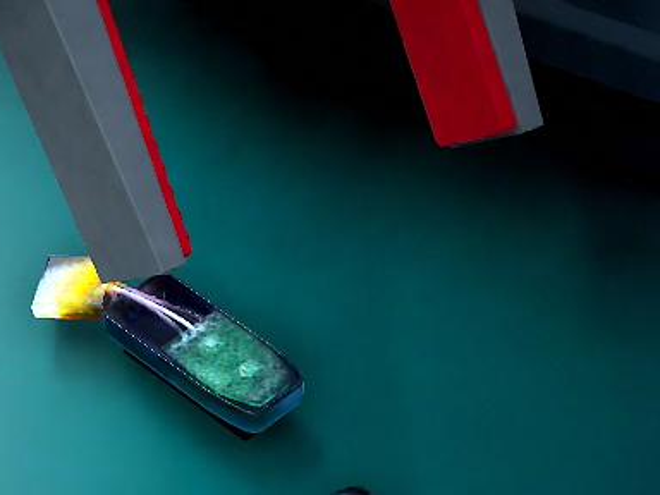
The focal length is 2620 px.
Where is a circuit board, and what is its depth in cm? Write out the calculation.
Location: (208, 346)
Opposite edges: (148, 371), (196, 290)
Size in pixels = sqrt((196 - 148)**2 + (371 - 290)**2) = 94 px
True size ~ 2.0 cm
Depth = focal length * true size / size in pixels = 2620 * 2.0 / 94 = 55.7 cm
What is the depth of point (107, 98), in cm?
40.9
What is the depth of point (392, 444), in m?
0.55
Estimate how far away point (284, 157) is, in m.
0.62
